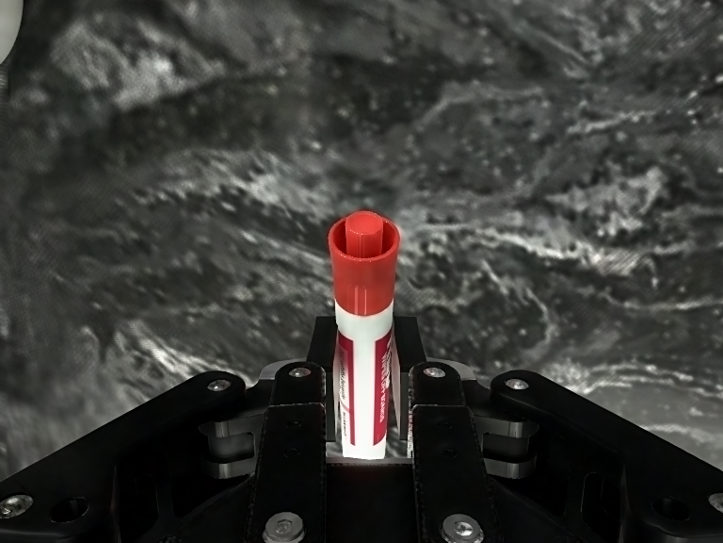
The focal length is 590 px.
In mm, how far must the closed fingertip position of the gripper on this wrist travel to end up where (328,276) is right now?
73

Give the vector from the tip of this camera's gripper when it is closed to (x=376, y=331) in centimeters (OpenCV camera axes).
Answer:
(0.3, -0.6, -1.7)

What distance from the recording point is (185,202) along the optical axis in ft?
0.889

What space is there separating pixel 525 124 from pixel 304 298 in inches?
4.59

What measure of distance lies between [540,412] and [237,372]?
188mm

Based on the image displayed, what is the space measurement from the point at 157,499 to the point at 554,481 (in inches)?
3.36

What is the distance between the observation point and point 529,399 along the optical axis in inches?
5.06

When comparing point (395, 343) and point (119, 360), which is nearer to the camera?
point (395, 343)

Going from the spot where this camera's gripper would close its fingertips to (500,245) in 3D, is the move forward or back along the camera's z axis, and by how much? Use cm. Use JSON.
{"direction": "forward", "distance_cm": 3.9}

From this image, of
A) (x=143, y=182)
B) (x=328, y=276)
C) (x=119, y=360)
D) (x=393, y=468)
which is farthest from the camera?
(x=119, y=360)

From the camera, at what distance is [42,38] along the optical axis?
0.907 ft

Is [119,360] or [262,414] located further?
[119,360]

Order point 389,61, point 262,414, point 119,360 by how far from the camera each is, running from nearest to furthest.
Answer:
1. point 262,414
2. point 389,61
3. point 119,360

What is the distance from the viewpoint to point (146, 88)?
26.3 centimetres

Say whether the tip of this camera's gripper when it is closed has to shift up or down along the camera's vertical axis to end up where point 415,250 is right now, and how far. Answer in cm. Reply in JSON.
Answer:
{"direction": "up", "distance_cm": 3.2}

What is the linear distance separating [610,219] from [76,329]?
266mm

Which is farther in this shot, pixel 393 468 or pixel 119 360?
pixel 119 360

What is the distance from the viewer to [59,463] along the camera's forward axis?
10.6 cm

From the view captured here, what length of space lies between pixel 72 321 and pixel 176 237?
88 millimetres

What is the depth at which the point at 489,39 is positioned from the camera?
20.9 cm

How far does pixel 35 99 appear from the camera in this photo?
0.287 meters

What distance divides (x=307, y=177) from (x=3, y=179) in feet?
0.571

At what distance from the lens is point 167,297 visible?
0.946 feet

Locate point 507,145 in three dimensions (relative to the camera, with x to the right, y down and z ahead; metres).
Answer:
(0.053, -0.046, 0.215)

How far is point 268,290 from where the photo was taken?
10.51 inches

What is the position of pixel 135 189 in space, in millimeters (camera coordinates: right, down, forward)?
(-106, -39, 279)

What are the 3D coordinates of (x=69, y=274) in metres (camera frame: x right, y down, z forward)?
(-0.151, 0.002, 0.308)
